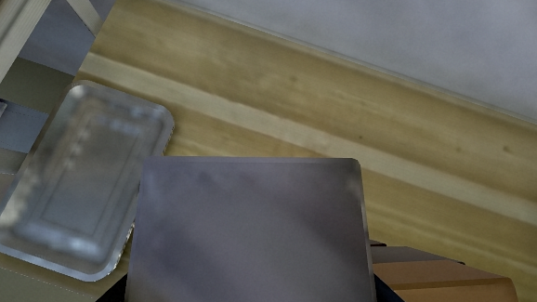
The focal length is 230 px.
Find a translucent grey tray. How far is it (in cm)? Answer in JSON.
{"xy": [66, 198], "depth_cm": 39.2}
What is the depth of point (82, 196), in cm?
39.4
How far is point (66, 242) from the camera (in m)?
0.379
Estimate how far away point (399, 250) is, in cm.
22.4
